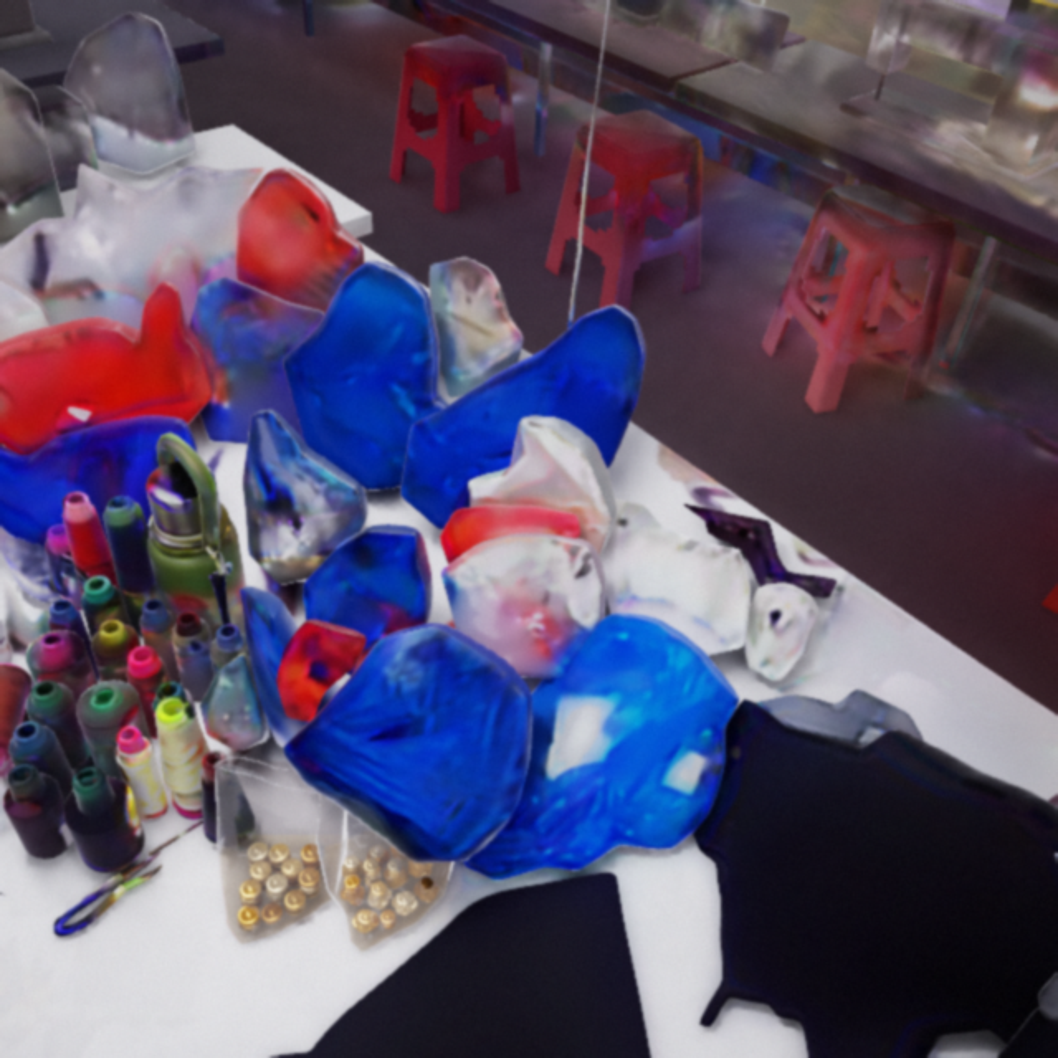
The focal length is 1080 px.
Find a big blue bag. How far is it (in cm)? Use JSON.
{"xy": [404, 751], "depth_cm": 91.7}
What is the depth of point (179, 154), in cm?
206.9
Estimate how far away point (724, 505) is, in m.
1.449
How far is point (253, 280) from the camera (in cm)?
156.7
